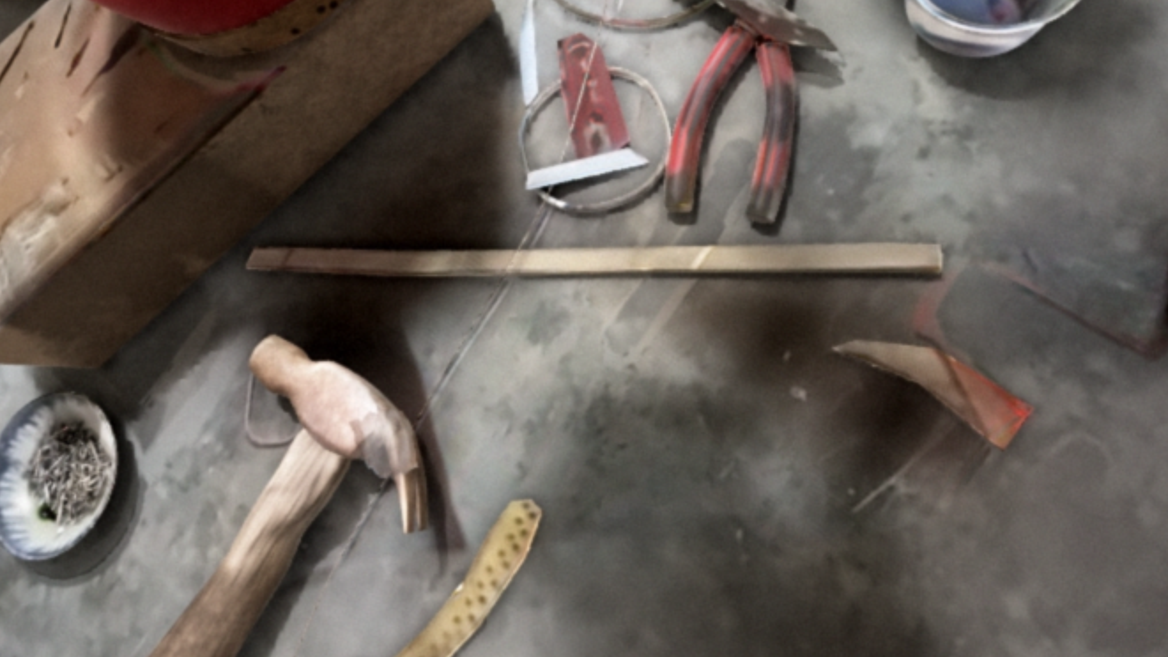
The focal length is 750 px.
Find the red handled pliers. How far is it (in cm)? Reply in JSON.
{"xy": [770, 52], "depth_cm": 42.0}
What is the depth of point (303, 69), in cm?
40.8
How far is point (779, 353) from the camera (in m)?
0.390
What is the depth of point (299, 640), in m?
0.410
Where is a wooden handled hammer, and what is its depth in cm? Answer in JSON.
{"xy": [331, 432], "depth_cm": 39.9}
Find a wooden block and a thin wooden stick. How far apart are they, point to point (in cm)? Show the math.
Wooden block: at (57, 239), depth ≈ 40.1 cm
Thin wooden stick: at (903, 261), depth ≈ 38.0 cm
Offset in the image plane ≈ 44.0 cm
Depth offset = 40.1 - 38.0 = 2.1 cm
Distance = sqrt(offset in the image plane^2 + depth offset^2) = sqrt(44.0^2 + 2.1^2) = 44.1 cm
